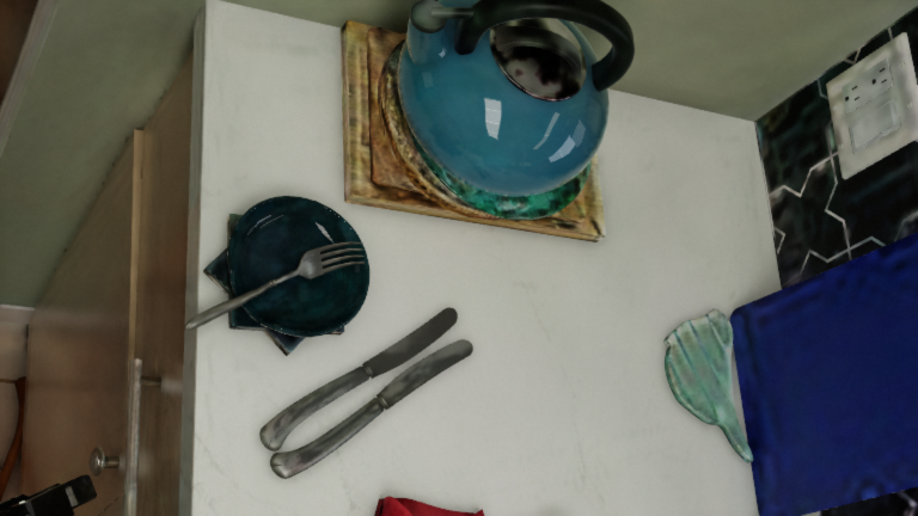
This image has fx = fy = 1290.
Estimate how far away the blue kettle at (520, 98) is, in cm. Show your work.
True size ≈ 19.3 cm
Edge pixels: (399, 98), (608, 98)
Size in pixels = 608 − 399 = 209 px
Distance = focal length × true size ÷ size in pixels = 1290 × 19.3 ÷ 209 = 119.1 cm
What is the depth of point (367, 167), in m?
1.19
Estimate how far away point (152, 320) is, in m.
1.26
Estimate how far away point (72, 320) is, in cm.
159.8
